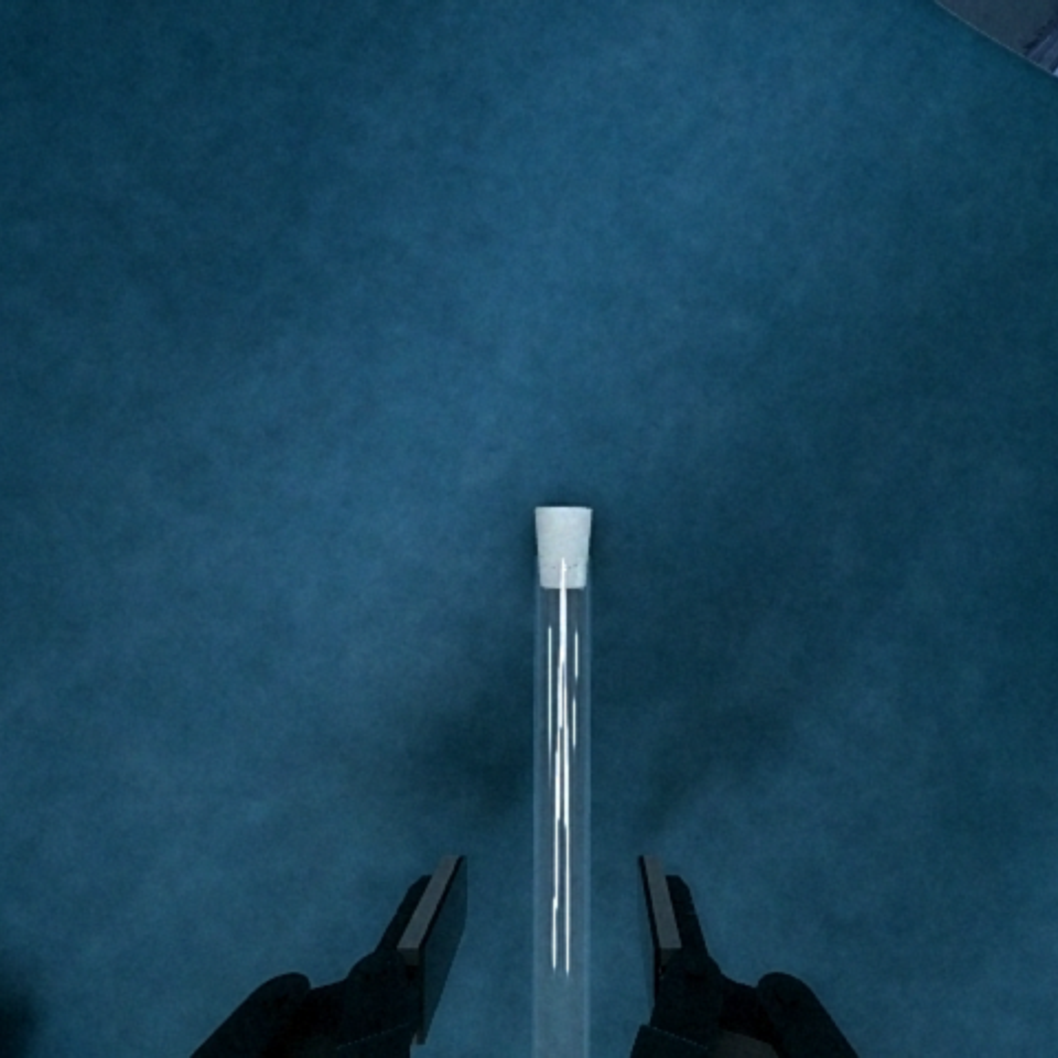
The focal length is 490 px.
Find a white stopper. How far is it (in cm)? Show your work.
Pixel: (554, 532)
Opposite edges: (535, 532), (590, 532)
Apparent size = 590 - 535 = 55 px
True size ~ 1.9 cm
Depth = focal length * true size / apparent size = 490 * 1.9 / 55 = 16.9 cm
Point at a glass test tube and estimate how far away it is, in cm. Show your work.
Pixel: (554, 730)
Opposite edges: (533, 806), (590, 806)
Apparent size = 590 - 533 = 57 px
True size ~ 1.9 cm
Depth = focal length * true size / apparent size = 490 * 1.9 / 57 = 16.3 cm
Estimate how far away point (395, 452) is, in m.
0.184
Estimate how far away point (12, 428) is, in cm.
18.3
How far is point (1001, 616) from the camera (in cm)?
18.4
